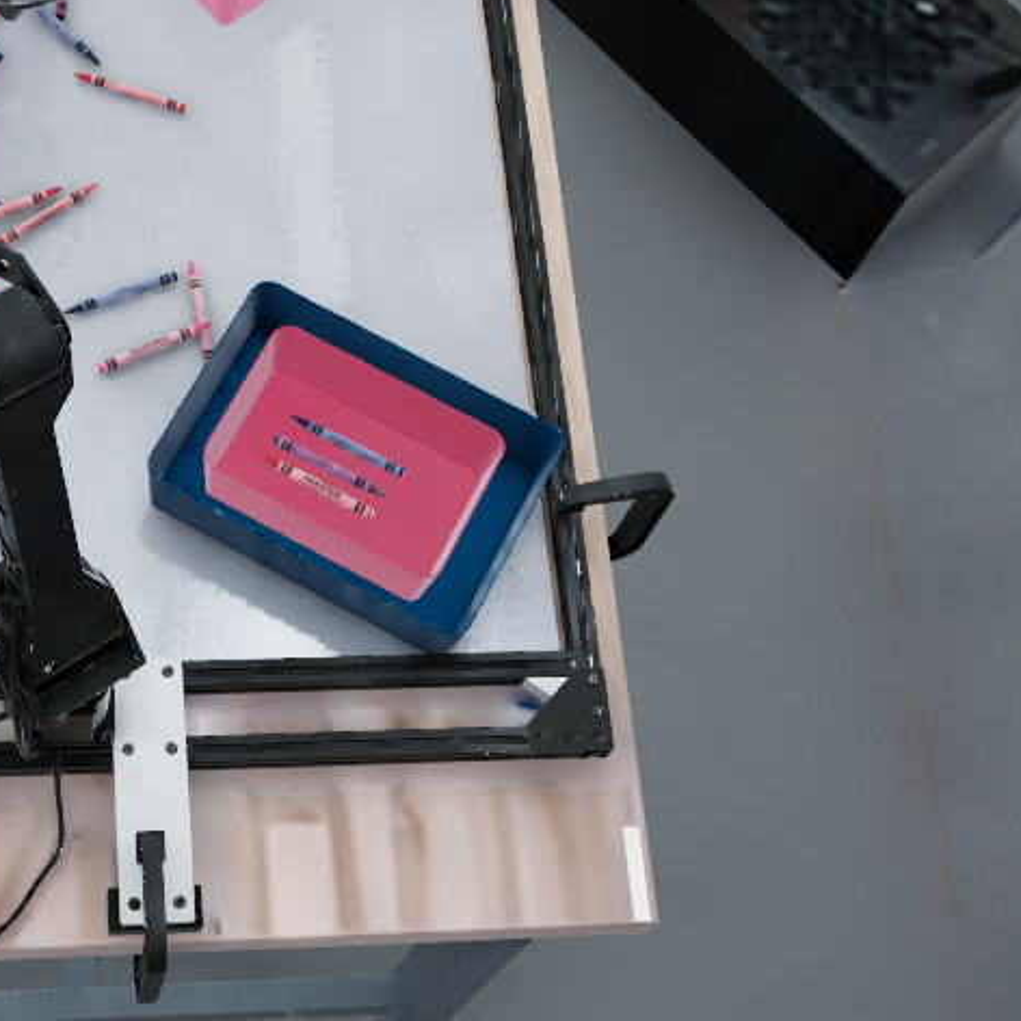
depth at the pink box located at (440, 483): 168 centimeters.
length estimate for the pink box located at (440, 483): 19 centimeters.
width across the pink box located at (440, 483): 14 centimeters.
